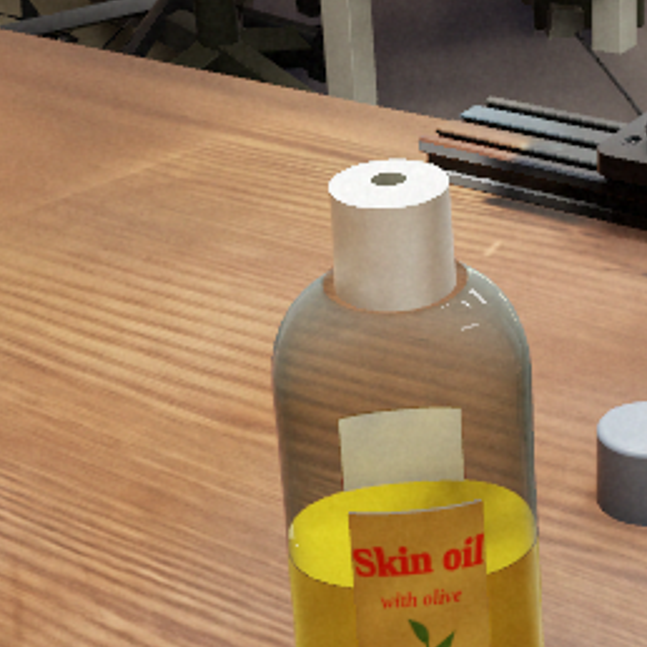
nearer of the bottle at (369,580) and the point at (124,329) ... the bottle at (369,580)
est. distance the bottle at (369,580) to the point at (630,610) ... 13 cm
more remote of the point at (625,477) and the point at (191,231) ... the point at (191,231)
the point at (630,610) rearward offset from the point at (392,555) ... 10 cm
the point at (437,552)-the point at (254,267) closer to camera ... the point at (437,552)
